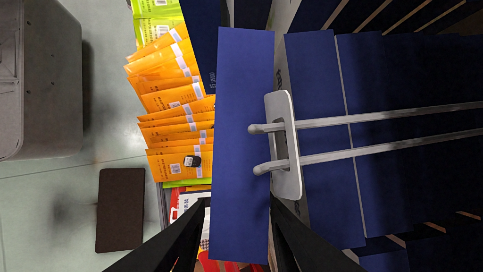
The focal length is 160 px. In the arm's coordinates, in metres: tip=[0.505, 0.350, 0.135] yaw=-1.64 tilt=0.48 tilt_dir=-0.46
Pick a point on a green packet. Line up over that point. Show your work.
Green packet: at (200, 180)
Where the gripper would land: (226, 183)
Gap right in the image ≈ -0.037 m
Gap up in the image ≈ -0.067 m
Image right, in the arm's axes = (cos(yaw), sin(yaw)) = (cos(-1.64), sin(-1.64)) = (-0.069, -0.998)
Image up, in the arm's axes = (-sin(yaw), cos(yaw)) = (0.998, -0.069)
Move = gap right × image right + gap up × image up = -0.037 × (-0.069, -0.998) + (-0.067) × (0.998, -0.069) = (-0.064, 0.042) m
New position = tip + move = (0.505, 0.350) + (-0.064, 0.042) = (0.441, 0.392) m
Distance to move = √((-0.064)² + 0.042²) = 0.077 m
Lined up to begin with (within 0.02 m)? 0.077 ≥ 0.02, so no
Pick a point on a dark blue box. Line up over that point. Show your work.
Dark blue box: at (251, 69)
Where the gripper would land: (226, 183)
Gap right in the image ≈ 0.000 m
Gap up in the image ≈ 0.082 m
Image right, in the arm's axes = (cos(yaw), sin(yaw)) = (cos(-1.64), sin(-1.64)) = (-0.069, -0.998)
Image up, in the arm's axes = (-sin(yaw), cos(yaw)) = (0.998, -0.069)
Move = gap right × image right + gap up × image up = 0.000 × (-0.069, -0.998) + 0.082 × (0.998, -0.069) = (0.082, -0.006) m
New position = tip + move = (0.505, 0.350) + (0.082, -0.006) = (0.587, 0.344) m
Distance to move = √(0.082² + (-0.006)²) = 0.082 m
Lined up to begin with (within 0.02 m)? 0.082 ≥ 0.02, so no
